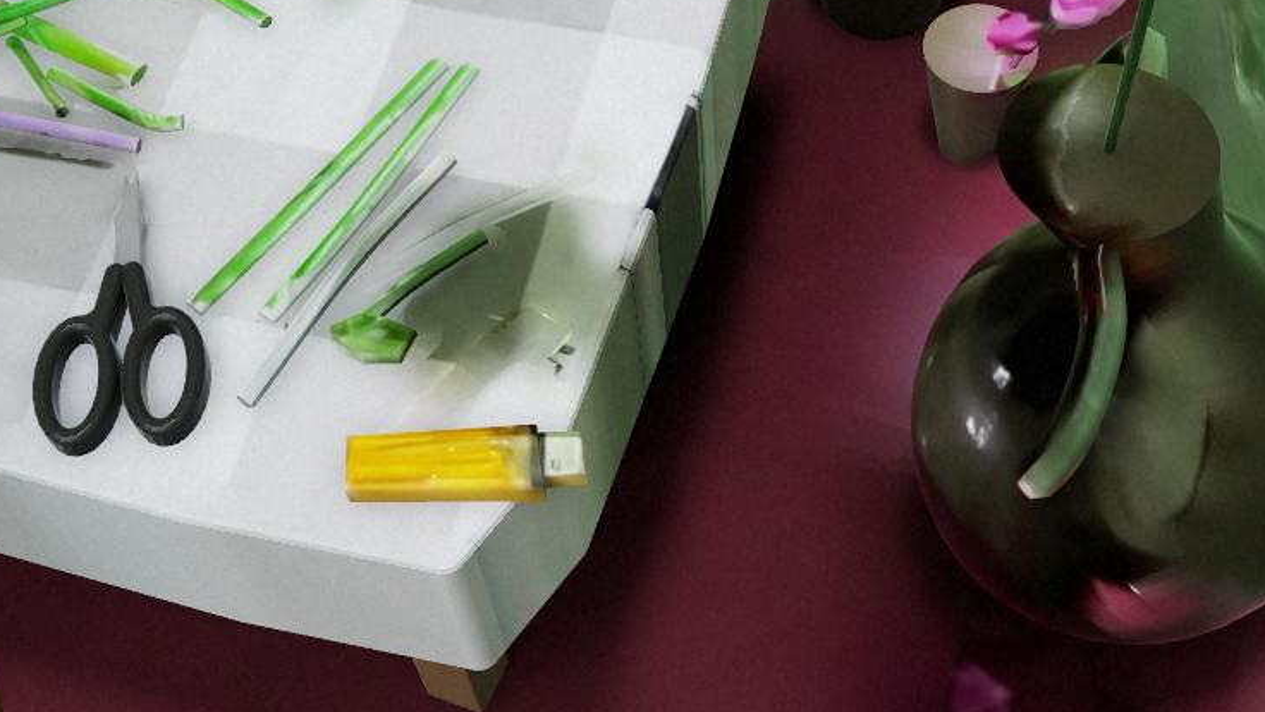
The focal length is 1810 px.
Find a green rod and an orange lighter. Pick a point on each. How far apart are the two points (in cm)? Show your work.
Green rod: at (83, 85), depth ≈ 70.8 cm
Orange lighter: at (499, 470), depth ≈ 61.5 cm
Difference across the image ≈ 22.9 cm
Depth difference = 70.8 − 61.5 = 9.3 cm
Distance = √(difference across the image² + depth difference²) = √(22.9² + 9.3²) = 24.7 cm
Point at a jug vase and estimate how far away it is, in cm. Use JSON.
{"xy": [1119, 494], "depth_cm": 70.0}
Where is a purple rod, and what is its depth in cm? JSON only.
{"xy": [110, 138], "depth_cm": 69.3}
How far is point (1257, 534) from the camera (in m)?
0.711
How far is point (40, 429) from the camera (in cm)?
64.0
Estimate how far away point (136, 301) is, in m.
0.652
